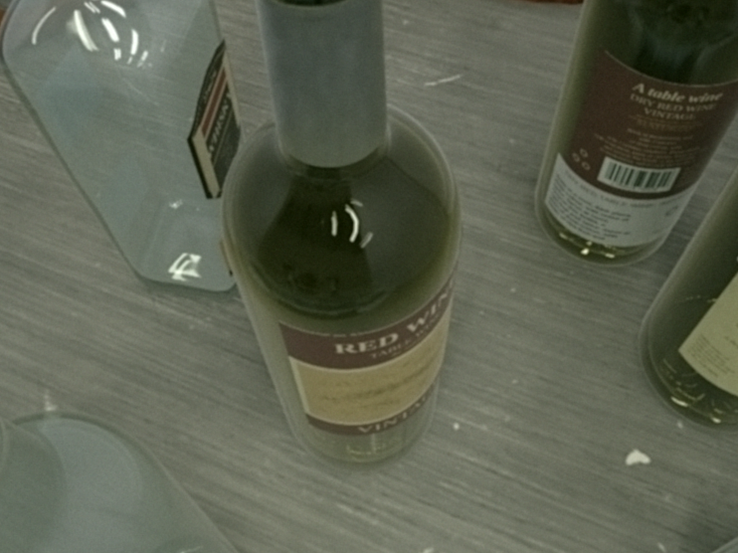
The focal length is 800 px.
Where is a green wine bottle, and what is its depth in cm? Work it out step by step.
Location: (380, 206)
Edge pixels: (220, 201), (436, 141)
Size in pixels = sqrt((436 - 220)^2 + (201 - 141)^2) = 224 px
True size ≈ 6.5 cm
Distance = focal length * true size / size in pixels = 800 * 6.5 / 224 = 23.2 cm
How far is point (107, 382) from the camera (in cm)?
40.6
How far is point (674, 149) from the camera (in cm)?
33.4
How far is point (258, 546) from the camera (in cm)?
35.9
